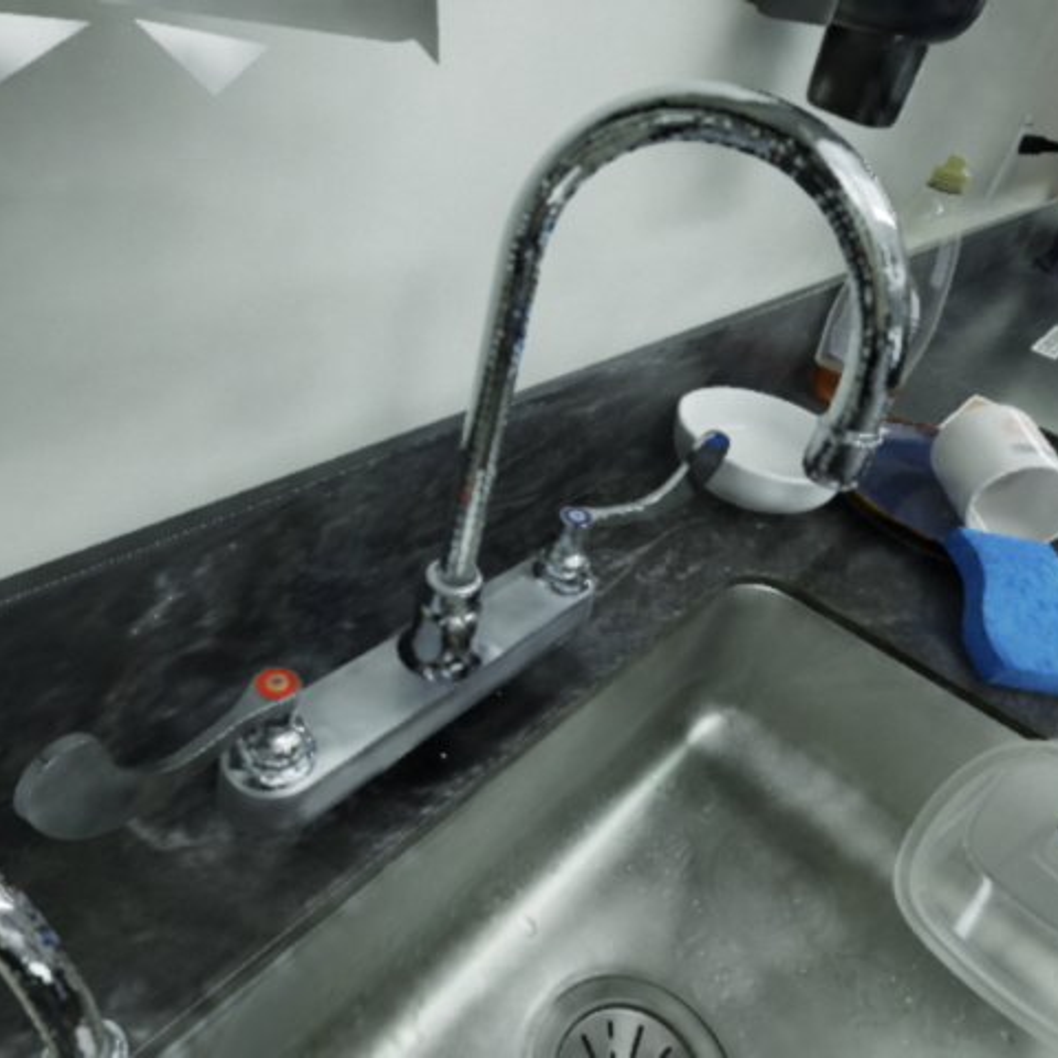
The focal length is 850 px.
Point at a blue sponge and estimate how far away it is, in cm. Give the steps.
Location: (1028, 613)
Endpoints: (995, 533), (1044, 691)
Span in the image = sqrt((1044 - 995)^2 + (691 - 533)^2) = 165 px
Real span ≈ 11.4 cm
Depth = focal length * real span / span in the image = 850 * 11.4 / 165 = 58.7 cm
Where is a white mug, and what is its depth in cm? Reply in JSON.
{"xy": [968, 459], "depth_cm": 65.3}
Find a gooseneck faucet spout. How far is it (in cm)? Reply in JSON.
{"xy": [851, 203], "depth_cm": 24.3}
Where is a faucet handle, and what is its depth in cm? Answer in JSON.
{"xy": [706, 466], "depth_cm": 50.1}
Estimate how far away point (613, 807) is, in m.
0.567
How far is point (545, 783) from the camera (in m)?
0.486
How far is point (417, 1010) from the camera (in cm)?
44.1
